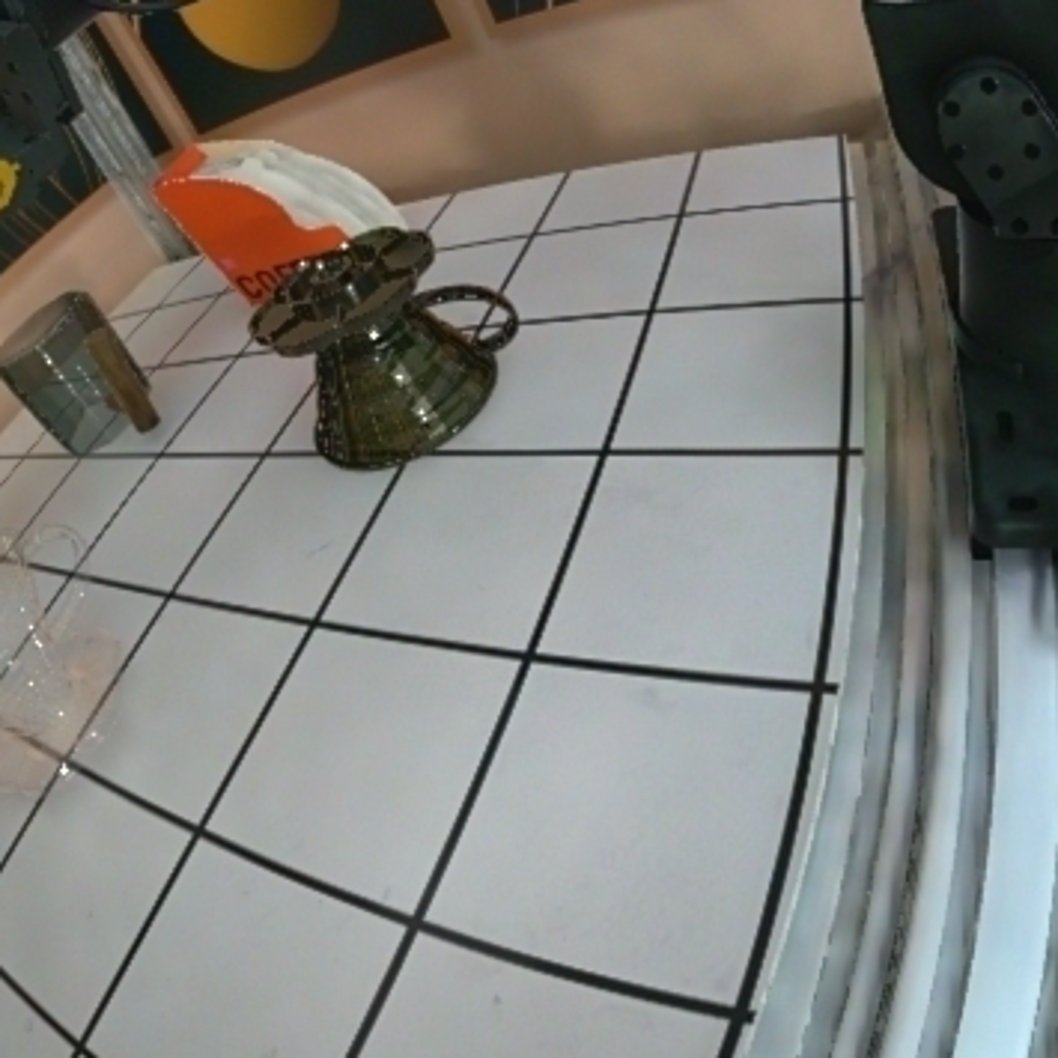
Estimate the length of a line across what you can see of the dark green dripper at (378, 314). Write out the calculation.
Physical span ≈ 11.3 cm
Edges: (337, 244), (450, 437)
Span in pixels = √((450 − 337)² + (437 − 244)²) = 224 px
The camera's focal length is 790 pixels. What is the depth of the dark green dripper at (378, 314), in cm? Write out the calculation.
Distance from the camera = focal length × physical span ÷ span in pixels = 790 × 11.3 ÷ 224 = 39.9 cm
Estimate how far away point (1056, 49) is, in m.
0.144
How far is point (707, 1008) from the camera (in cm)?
15.9
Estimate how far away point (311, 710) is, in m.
0.290
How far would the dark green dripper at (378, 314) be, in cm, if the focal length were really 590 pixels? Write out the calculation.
Distance from the camera = focal length × physical span ÷ span in pixels = 590 × 11.3 ÷ 224 = 29.8 cm
